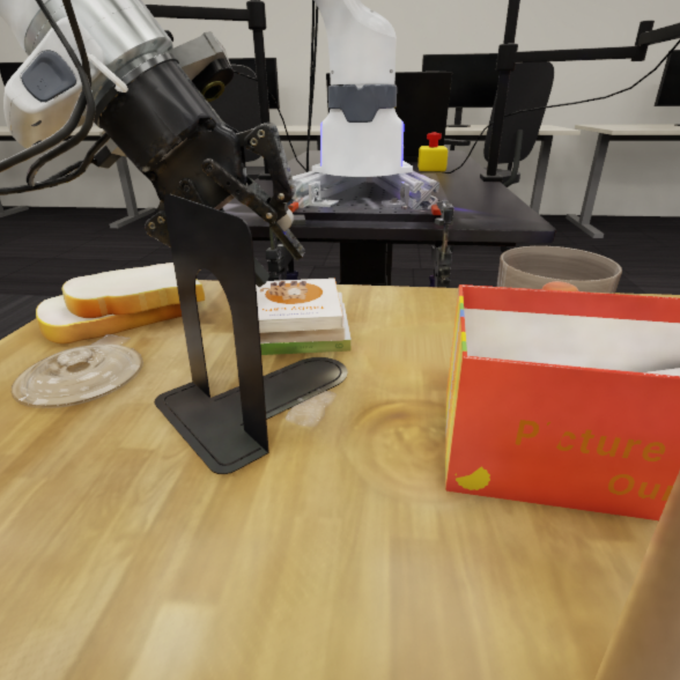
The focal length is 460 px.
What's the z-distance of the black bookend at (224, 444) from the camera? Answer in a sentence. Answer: From the viewpoint of this photo, the black bookend at (224, 444) is 31.4 centimeters away.
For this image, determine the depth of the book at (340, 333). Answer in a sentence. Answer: The distance between the lens and the book at (340, 333) is 42.1 centimeters.
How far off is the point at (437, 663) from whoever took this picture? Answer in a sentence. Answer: Along the camera's viewing axis, the point at (437, 663) is 19.3 centimeters out.
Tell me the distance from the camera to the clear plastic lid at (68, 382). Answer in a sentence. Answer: The camera is separated from the clear plastic lid at (68, 382) by 36.4 centimeters.
